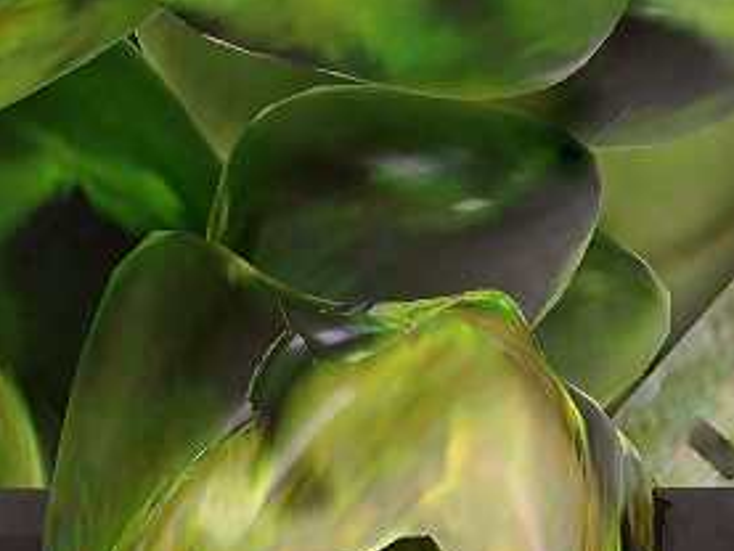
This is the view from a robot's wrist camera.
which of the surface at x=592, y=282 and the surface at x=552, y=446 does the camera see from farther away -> the surface at x=592, y=282
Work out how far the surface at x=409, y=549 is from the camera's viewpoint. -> 7.1 inches
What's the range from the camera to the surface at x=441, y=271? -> 8.7 inches
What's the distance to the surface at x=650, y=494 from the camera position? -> 7.6 inches
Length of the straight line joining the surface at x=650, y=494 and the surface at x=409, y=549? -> 1.3 inches
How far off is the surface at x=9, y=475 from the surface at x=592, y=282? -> 4.2 inches
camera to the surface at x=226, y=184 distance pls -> 9.2 inches
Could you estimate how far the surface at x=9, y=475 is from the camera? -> 8.9 inches
